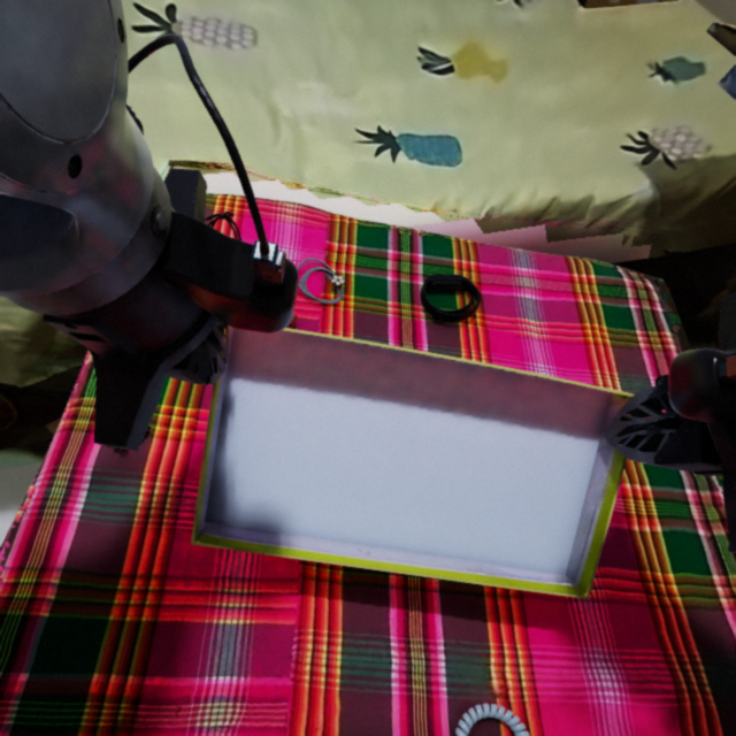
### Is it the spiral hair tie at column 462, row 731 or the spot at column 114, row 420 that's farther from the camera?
The spiral hair tie at column 462, row 731, it's more distant.

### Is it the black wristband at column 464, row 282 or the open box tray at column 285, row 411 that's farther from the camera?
The black wristband, it's more distant.

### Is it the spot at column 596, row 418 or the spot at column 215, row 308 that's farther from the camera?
The spot at column 596, row 418, it's more distant.

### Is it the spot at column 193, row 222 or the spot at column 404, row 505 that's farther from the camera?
The spot at column 404, row 505, it's more distant.

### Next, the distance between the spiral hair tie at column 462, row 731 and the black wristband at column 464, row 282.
It comes to 41.9 centimeters.

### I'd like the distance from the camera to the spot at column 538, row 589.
Close to 40.3 centimeters.

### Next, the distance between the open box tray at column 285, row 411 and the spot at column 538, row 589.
They're about 22.3 centimeters apart.

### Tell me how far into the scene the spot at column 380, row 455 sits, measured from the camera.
The spot at column 380, row 455 sits about 41.0 centimeters away.

